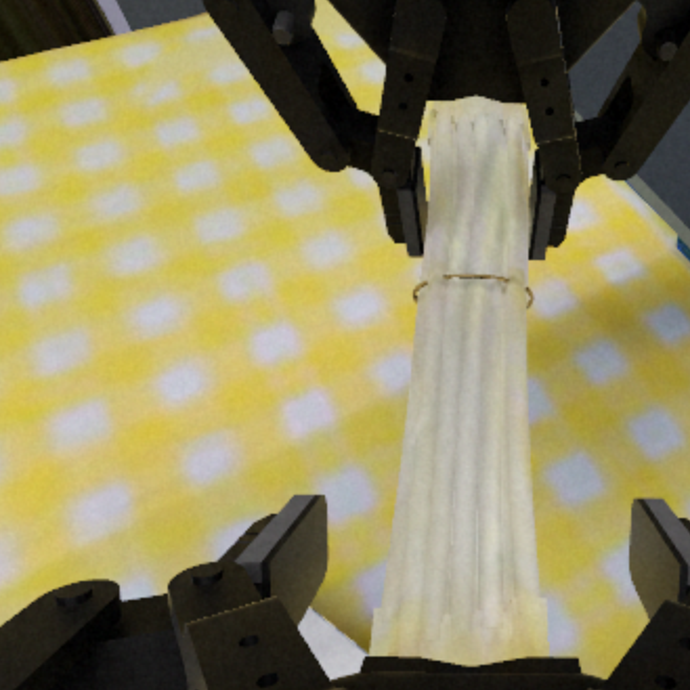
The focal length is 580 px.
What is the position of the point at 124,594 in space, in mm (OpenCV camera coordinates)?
(-89, 118, 310)

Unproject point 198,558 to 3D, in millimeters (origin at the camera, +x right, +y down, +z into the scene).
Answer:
(-59, 105, 311)

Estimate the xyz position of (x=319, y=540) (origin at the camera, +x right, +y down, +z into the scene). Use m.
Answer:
(-0.001, 0.047, 0.146)

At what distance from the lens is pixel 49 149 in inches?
19.75

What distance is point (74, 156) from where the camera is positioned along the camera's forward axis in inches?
19.44

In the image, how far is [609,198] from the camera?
0.38 m

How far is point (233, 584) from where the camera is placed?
107 mm

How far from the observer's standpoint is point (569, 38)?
0.464ft

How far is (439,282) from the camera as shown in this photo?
0.636ft

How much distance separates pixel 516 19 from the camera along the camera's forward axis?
0.13 meters

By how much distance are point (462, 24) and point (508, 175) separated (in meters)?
0.09

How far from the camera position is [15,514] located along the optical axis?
1.134ft

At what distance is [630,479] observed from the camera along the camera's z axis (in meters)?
0.28
